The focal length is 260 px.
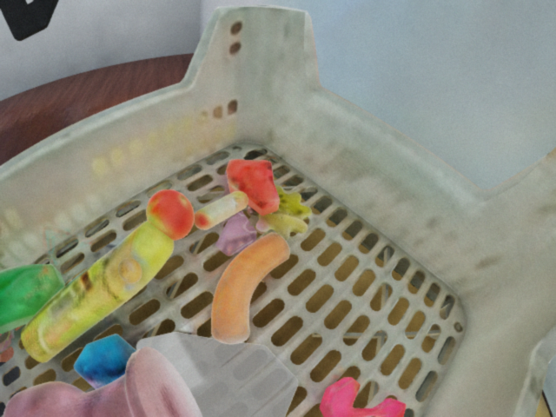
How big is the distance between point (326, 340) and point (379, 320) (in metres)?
0.036

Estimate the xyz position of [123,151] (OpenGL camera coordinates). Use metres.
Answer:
(-0.104, 0.039, -0.155)

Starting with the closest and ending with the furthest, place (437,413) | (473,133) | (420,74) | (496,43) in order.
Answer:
(437,413)
(496,43)
(473,133)
(420,74)

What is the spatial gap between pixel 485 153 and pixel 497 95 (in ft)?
0.188

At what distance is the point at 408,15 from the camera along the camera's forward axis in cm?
22.6

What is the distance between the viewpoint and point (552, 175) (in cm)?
8.1

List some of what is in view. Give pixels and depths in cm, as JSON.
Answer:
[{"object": "light purple toy", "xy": [234, 228], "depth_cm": 17.5}, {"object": "cream plastic basket", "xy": [106, 165], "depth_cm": 15.0}, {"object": "yellow-green toy", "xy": [287, 206], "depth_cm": 19.3}, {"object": "orange toy sausage", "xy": [254, 255], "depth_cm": 14.6}]

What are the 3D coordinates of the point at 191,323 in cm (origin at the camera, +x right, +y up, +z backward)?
(-4.8, -6.3, -13.1)

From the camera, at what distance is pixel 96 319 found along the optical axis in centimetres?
10.2

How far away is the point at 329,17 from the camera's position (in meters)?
0.362

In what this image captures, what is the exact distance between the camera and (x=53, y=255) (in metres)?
0.140

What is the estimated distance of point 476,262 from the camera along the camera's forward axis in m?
0.136

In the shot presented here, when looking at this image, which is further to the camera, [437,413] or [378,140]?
[378,140]

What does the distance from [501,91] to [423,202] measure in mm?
150

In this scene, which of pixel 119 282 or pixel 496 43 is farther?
pixel 496 43

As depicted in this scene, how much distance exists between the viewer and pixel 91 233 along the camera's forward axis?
0.167 meters

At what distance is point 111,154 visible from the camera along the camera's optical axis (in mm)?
149
